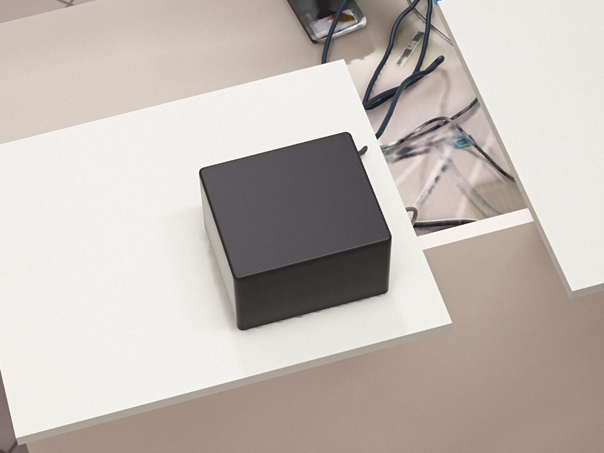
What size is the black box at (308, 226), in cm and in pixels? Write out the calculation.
Actual span ~ 16.5 cm
Edge pixels: (212, 251), (380, 208)
Span in the image = sqrt((380 - 212)**2 + (251 - 208)**2) = 173 px
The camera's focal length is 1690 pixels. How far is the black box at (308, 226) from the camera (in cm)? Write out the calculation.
Distance from the camera = focal length * actual span / span in the image = 1690 * 16.5 / 173 = 161.2 cm
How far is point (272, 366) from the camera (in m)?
1.57
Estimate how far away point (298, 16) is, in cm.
209.7
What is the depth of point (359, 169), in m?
1.57
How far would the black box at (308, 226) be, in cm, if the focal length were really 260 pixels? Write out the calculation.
Distance from the camera = focal length * actual span / span in the image = 260 * 16.5 / 173 = 24.8 cm
